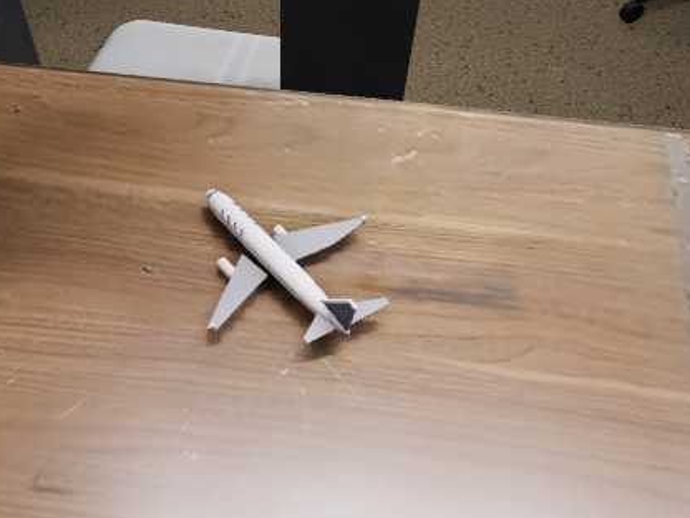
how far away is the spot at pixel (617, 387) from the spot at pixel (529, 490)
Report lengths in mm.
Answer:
87 mm
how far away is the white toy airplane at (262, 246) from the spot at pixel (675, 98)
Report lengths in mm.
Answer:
1716 mm
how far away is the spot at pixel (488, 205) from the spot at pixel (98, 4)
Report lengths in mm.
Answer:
1826 mm
